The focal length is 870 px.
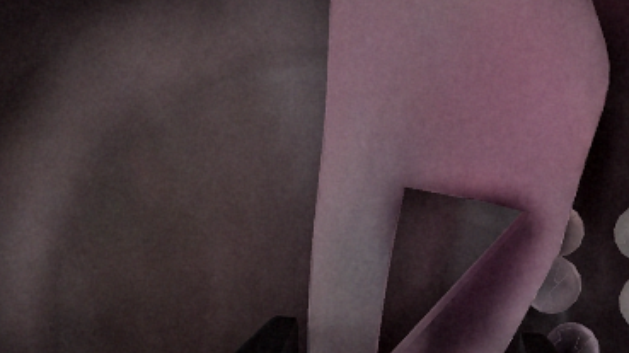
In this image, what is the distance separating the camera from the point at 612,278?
0.120 metres

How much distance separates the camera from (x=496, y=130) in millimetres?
102

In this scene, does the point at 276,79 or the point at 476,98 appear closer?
the point at 476,98

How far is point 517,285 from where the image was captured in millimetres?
105

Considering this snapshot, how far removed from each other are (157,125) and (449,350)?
0.056 meters

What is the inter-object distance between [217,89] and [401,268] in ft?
0.126

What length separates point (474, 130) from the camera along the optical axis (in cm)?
10.2

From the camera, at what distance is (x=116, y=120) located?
0.432ft

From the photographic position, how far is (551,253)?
10.4 centimetres

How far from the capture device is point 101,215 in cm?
13.5

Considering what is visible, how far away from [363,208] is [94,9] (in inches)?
1.86

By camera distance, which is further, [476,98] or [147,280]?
[147,280]

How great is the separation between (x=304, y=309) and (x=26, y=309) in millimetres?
43

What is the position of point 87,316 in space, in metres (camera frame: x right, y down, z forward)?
(-0.035, 0.022, 0.138)

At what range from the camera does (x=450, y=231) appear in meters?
0.128

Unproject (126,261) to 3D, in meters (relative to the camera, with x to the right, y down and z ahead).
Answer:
(-0.029, 0.013, 0.136)

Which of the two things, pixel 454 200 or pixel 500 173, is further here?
pixel 454 200

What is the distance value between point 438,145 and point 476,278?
0.017m

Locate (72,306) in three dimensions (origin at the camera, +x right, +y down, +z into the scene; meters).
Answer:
(-0.037, 0.020, 0.138)

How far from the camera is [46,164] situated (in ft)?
0.430
